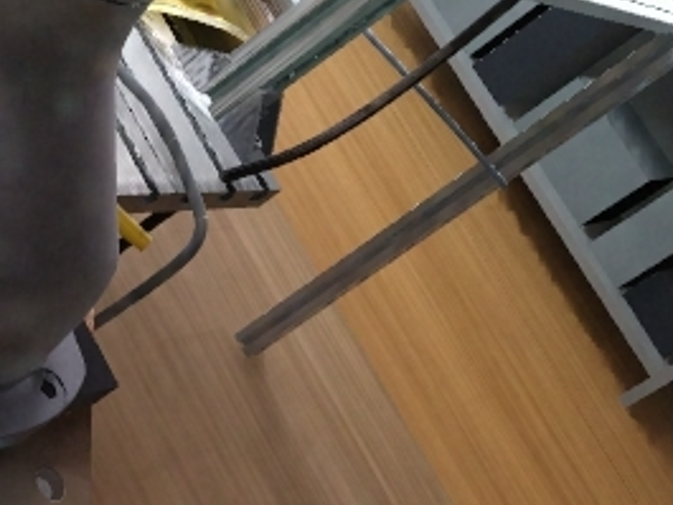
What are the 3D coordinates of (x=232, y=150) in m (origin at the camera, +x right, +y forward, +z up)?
(-0.063, 0.902, 0.061)

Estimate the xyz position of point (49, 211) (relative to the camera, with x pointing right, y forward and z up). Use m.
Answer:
(-0.099, 0.511, 0.014)

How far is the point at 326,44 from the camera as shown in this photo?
34.57 inches

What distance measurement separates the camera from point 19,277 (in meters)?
0.503

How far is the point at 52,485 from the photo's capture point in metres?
0.589

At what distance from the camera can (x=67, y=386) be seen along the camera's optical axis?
0.587m

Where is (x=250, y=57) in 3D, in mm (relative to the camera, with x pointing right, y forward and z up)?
(-52, 893, 118)

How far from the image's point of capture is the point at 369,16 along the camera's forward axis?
0.877m

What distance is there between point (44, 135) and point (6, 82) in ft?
0.079

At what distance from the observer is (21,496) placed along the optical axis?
0.564 m

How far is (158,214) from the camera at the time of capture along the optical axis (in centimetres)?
87.0

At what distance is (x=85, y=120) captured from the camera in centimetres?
52.3

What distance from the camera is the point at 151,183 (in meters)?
0.808
